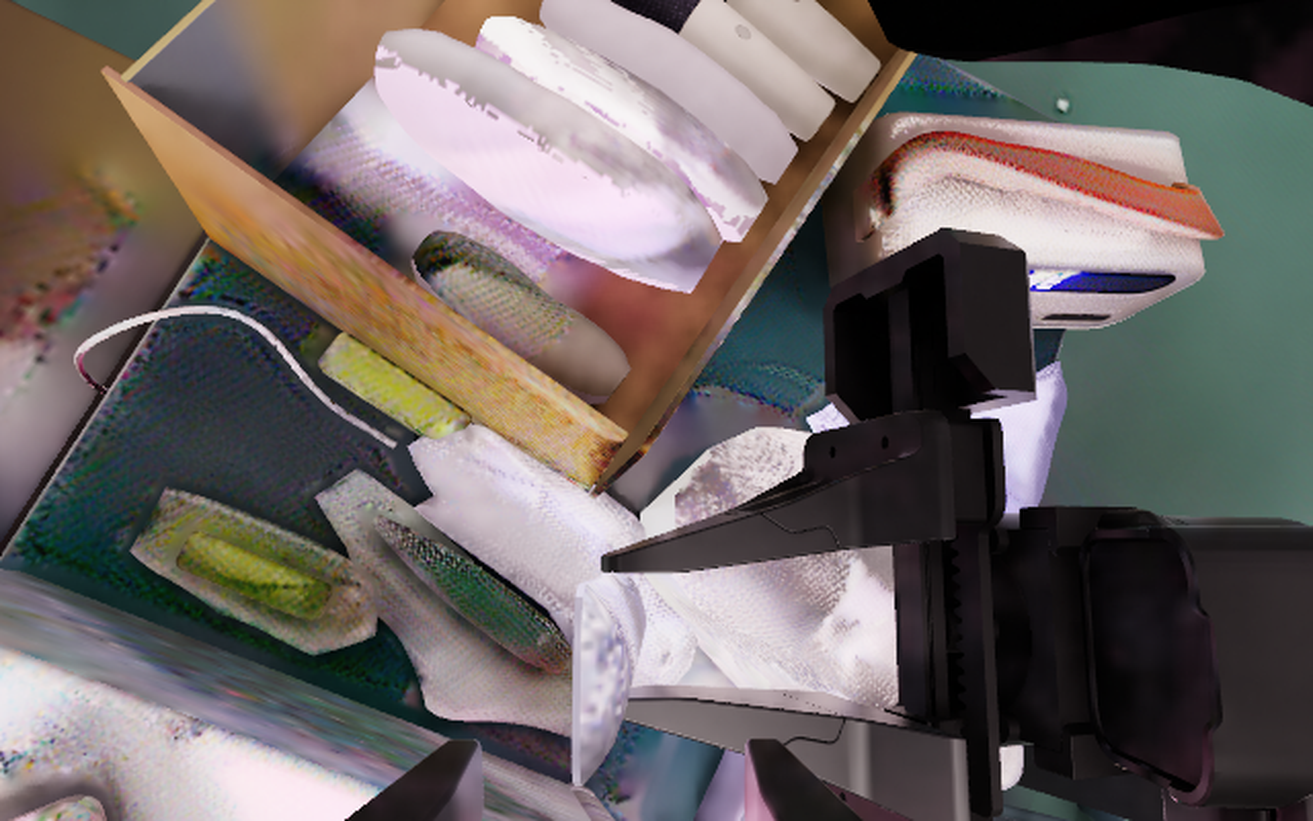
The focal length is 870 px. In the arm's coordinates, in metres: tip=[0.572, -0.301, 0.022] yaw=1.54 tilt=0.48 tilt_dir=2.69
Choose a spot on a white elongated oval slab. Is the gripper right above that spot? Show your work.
White elongated oval slab: at (651, 226)
Spot straight below the gripper: (594, 754)
Offset right in the picture ≈ 0.044 m
Offset up in the picture ≈ 0.165 m
Picture right, in the arm's axes = (cos(yaw), sin(yaw)) = (cos(1.54), sin(1.54)) = (0.031, 1.000)
Picture up, in the arm's axes = (-sin(yaw), cos(yaw)) = (-1.000, 0.031)
Move = offset right × picture right + offset up × picture up = 0.044 × (0.031, 1.000) + 0.165 × (-1.000, 0.031) = (-0.164, 0.049) m
New position = tip + move = (0.572, -0.301) + (-0.164, 0.049) = (0.408, -0.252) m
Length of the move = √((-0.164)² + 0.049²) = 0.171 m
Lined up (within 0.02 m)? 0.171 ≥ 0.02, so no
